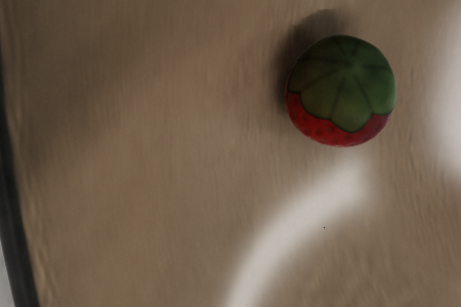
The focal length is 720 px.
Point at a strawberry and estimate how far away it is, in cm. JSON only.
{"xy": [328, 91], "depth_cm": 19.5}
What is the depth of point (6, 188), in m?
0.121
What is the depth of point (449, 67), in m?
0.253
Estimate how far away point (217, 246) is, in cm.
21.1
